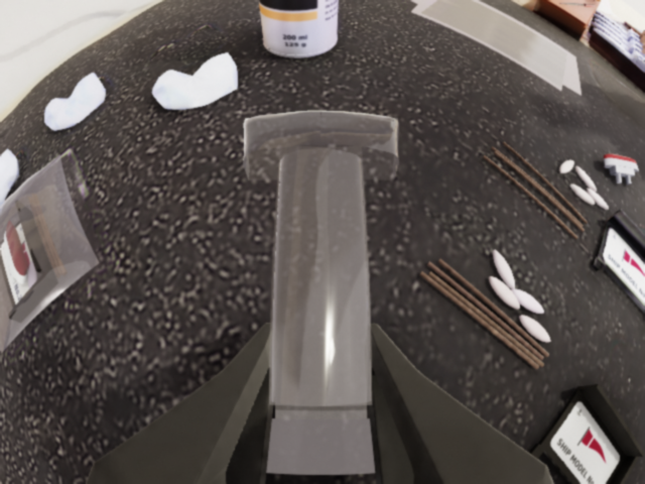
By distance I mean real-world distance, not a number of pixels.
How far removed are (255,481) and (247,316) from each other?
6.7 centimetres

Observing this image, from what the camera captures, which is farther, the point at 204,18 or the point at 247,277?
the point at 204,18

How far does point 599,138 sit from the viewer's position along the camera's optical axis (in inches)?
7.24

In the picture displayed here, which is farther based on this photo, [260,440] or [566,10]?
[566,10]

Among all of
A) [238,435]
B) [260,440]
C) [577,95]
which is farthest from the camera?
[577,95]

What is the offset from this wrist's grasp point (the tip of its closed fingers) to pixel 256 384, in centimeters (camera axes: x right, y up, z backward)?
(-1.6, -0.4, 3.2)

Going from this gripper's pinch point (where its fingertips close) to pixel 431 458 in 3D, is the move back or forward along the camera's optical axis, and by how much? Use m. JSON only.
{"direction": "back", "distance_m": 0.066}

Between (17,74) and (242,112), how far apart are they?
293 mm

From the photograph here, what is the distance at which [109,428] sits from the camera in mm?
107

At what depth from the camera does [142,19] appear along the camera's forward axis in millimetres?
244

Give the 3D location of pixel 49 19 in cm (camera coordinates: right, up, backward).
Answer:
(-28.1, 22.9, -20.3)

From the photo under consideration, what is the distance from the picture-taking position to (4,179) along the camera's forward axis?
150 mm

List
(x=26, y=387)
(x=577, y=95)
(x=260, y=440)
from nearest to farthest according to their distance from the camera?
(x=260, y=440) → (x=26, y=387) → (x=577, y=95)

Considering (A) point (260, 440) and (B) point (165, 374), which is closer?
(A) point (260, 440)

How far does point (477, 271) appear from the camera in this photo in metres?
0.139

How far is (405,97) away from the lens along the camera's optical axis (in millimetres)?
186

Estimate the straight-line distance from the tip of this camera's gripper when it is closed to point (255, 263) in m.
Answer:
0.047

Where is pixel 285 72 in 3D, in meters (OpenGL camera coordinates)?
(-0.024, 0.110, -0.195)

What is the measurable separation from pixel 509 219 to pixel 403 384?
0.399ft

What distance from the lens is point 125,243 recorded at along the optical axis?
0.143 meters

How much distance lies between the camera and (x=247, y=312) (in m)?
0.131

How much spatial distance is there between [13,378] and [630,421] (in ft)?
1.075

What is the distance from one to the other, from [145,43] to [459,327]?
12.09 inches

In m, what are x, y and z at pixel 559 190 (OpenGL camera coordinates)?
(0.141, 0.031, -0.161)

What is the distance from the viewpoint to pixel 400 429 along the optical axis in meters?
0.062

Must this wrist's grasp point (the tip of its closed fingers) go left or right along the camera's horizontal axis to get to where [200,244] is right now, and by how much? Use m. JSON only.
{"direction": "left", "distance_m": 0.055}

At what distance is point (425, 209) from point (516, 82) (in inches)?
6.04
